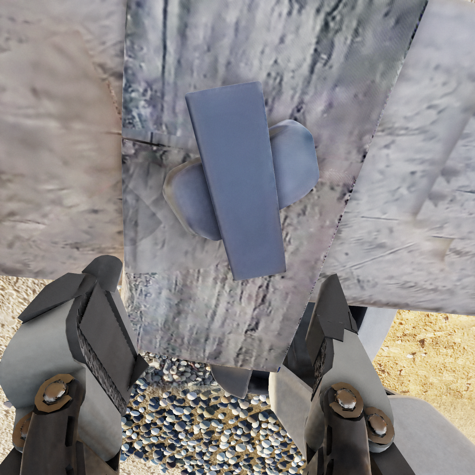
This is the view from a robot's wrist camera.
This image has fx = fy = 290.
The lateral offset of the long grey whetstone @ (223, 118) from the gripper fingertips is 0.3cm left.
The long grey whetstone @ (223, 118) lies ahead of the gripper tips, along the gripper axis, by 10.9cm.
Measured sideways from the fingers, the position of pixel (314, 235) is 8.0cm right.
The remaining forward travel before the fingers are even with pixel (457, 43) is 20.9cm.
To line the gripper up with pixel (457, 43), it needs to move 19.1cm right.
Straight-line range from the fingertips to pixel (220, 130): 11.0cm.
